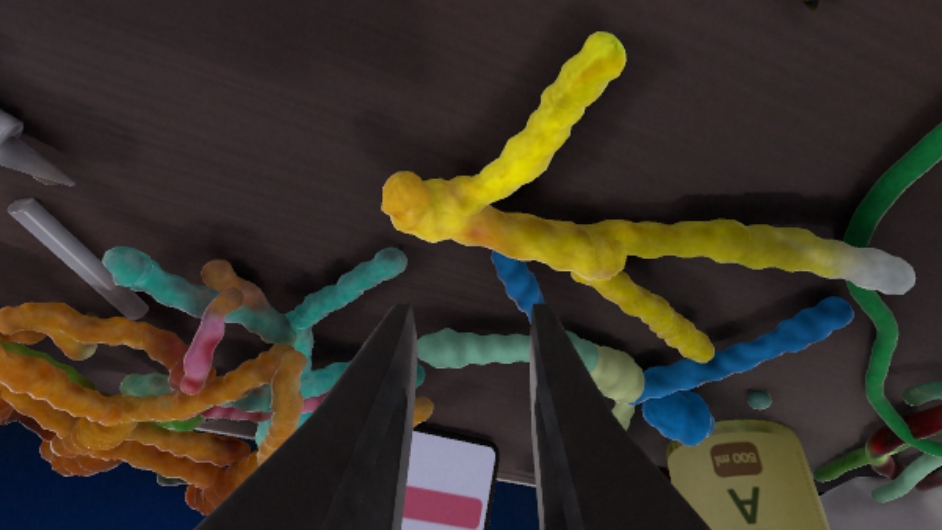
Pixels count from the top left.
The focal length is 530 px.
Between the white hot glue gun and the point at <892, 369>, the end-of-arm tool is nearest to the white hot glue gun.
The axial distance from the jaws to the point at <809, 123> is 2.0 inches.
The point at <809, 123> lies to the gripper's right.
